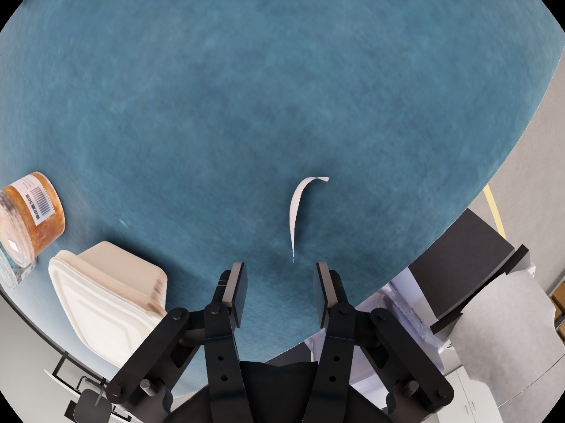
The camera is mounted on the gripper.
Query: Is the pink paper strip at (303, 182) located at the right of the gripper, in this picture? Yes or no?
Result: Yes
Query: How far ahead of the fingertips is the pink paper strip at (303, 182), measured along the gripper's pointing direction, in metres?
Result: 0.030 metres
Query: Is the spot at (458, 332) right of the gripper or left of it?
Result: Right
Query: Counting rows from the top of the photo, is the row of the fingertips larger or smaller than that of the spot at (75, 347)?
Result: Smaller
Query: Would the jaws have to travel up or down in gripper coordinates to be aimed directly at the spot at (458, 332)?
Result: Down
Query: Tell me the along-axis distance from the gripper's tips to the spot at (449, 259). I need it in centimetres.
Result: 10.6 centimetres
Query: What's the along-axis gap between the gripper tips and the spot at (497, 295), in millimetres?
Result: 9 millimetres
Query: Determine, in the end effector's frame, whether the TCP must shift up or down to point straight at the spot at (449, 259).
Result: Down
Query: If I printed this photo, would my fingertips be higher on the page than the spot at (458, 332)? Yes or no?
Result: Yes
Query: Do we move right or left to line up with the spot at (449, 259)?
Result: Right
